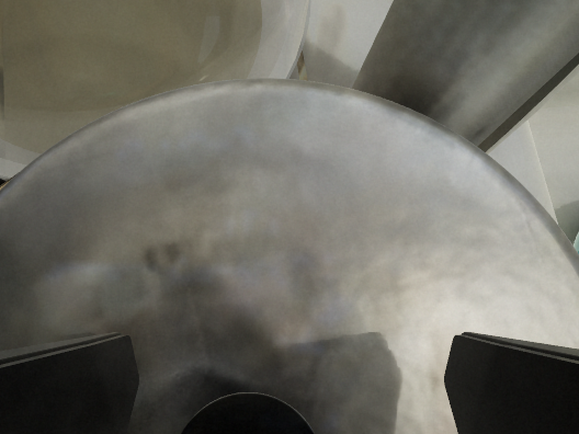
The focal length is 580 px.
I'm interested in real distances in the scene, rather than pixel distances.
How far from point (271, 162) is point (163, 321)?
40 mm

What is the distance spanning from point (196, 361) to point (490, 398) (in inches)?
2.33

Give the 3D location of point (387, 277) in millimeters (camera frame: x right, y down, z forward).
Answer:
(20, 13, 119)

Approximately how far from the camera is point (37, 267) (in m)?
0.12

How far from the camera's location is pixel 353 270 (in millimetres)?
119

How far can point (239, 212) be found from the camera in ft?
0.40

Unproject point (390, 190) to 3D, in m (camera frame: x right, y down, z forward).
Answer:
(0.022, -0.006, 0.124)

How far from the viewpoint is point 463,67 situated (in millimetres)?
131

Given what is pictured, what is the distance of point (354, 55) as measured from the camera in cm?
23.1

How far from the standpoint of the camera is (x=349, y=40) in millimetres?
233

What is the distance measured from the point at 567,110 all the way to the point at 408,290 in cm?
40.9

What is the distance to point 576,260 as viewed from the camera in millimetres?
123

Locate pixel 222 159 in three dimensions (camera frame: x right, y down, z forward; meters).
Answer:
(-0.015, -0.012, 0.125)

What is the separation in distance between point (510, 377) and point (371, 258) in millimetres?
51

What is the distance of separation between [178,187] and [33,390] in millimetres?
69

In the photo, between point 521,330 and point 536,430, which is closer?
point 536,430

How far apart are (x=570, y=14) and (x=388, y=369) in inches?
3.01

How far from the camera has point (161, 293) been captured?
0.388 ft

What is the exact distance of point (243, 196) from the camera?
0.404 ft

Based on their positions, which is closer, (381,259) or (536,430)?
(536,430)

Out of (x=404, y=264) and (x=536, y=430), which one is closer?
(x=536, y=430)
